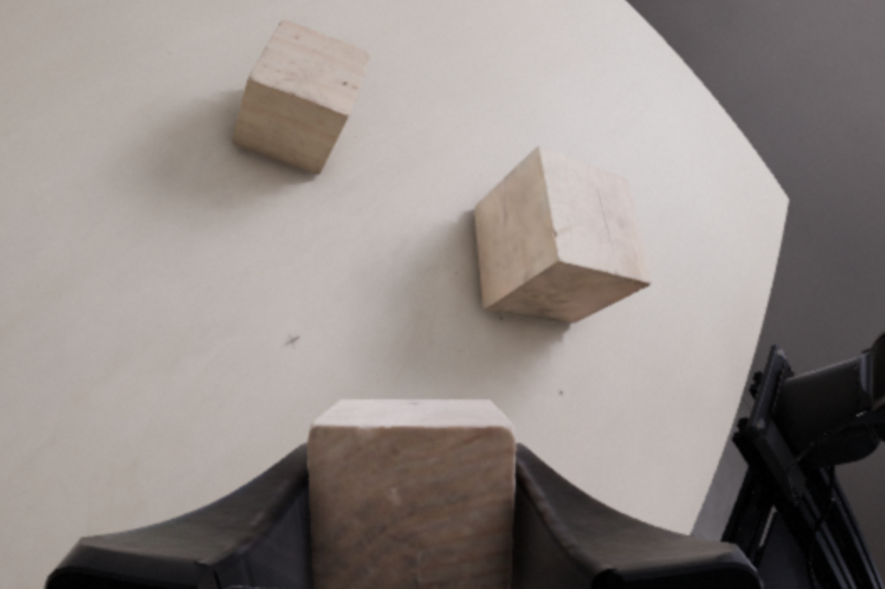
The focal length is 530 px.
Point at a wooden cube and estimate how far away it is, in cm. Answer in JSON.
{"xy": [568, 272], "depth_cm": 29.2}
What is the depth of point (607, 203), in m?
0.31
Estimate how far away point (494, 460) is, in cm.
9.5
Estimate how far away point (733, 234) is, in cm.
54.2
